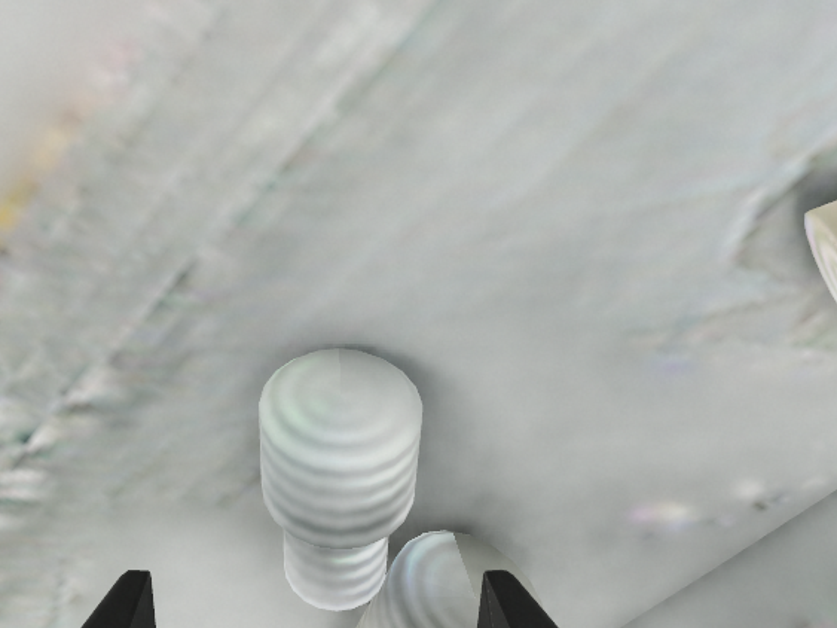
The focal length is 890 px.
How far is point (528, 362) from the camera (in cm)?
14.2
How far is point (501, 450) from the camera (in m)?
0.152
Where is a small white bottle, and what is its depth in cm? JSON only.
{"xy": [311, 476], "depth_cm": 12.3}
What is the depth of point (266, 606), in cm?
17.7
